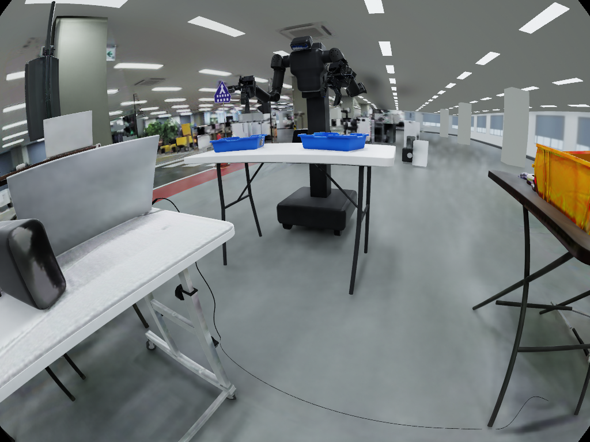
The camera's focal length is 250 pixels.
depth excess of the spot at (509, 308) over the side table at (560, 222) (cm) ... 65
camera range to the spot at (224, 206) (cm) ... 154
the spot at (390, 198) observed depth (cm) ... 287
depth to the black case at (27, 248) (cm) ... 20
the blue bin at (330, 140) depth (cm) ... 113
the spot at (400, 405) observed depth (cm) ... 68
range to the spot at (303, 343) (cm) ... 102
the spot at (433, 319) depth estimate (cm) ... 106
